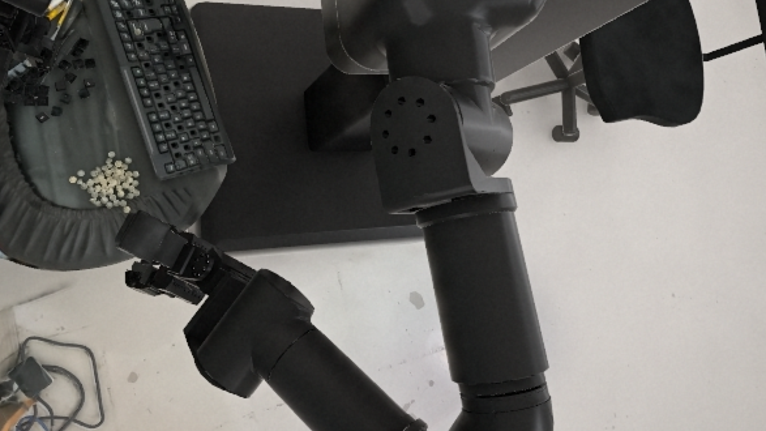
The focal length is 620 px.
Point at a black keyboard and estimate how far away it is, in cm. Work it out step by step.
Pixel: (182, 81)
Endpoints: (121, 73), (196, 47)
Size in the image = sqrt((196 - 121)^2 + (73 - 47)^2) = 79 px
Physical size: about 14.4 cm
Depth = focal length * physical size / size in the image = 620 * 14.4 / 79 = 113.0 cm
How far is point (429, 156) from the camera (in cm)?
51.1
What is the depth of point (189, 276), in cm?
70.9
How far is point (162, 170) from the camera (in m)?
1.09
